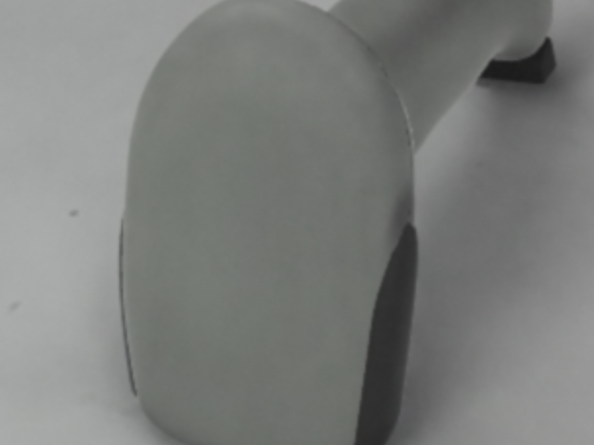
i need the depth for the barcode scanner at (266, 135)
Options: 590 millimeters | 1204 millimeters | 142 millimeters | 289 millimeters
289 millimeters
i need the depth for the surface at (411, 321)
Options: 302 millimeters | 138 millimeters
302 millimeters
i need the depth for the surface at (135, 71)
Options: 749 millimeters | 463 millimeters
463 millimeters
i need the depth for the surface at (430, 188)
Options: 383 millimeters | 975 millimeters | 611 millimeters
383 millimeters
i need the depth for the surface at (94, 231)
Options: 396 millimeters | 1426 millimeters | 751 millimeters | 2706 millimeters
396 millimeters
